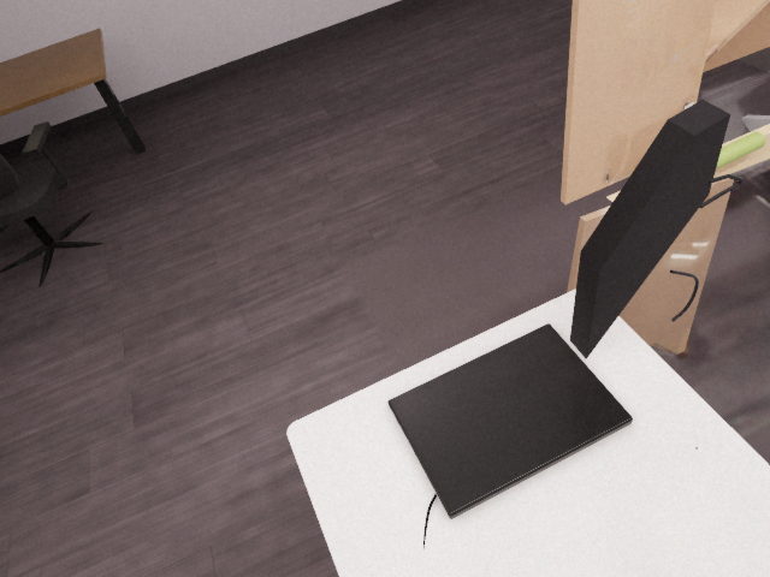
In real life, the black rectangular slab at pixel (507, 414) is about 37.9 cm long.
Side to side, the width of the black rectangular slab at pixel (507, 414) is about 26.0 cm.
